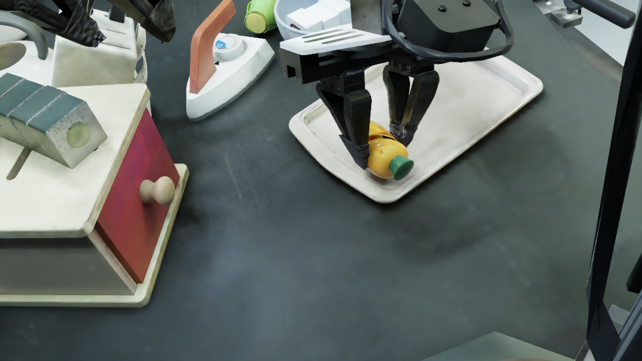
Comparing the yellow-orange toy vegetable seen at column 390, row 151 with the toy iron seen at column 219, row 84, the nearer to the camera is the yellow-orange toy vegetable.
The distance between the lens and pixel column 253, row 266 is 45 cm.
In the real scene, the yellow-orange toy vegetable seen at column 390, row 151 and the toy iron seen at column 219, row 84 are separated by 22 cm, point to point.
